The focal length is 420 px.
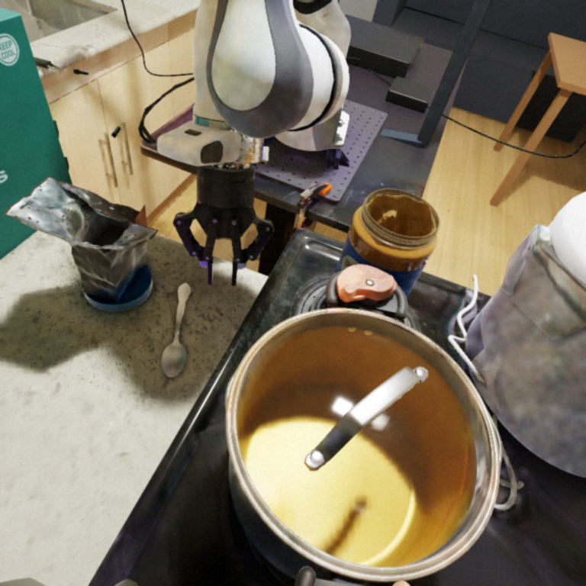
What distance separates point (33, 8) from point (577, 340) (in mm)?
1907

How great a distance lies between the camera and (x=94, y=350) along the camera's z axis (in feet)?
1.821

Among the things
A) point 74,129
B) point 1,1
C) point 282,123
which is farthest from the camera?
point 1,1

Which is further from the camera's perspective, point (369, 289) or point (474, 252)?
point (474, 252)

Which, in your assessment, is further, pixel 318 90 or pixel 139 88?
pixel 139 88

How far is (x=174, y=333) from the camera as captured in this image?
1.940ft

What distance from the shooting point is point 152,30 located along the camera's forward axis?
4.628 ft

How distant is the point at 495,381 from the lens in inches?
19.17

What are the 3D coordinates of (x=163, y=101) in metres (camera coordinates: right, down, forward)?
(-0.503, -0.746, 1.620)

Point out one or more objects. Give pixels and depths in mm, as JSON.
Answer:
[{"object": "foil pouch", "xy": [102, 252], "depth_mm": 513}, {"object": "silver spoon", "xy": [175, 361], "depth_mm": 562}]

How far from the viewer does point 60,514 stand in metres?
0.429

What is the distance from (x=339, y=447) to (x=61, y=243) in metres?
0.582

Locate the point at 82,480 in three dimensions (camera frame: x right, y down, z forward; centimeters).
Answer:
(-22.8, 20.4, 45.3)

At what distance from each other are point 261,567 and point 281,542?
0.415 feet

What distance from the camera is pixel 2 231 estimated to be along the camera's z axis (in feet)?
2.004

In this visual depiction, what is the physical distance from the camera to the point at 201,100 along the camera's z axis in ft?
1.563

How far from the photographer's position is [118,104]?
138.4 cm

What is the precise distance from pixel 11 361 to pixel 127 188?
121.9cm
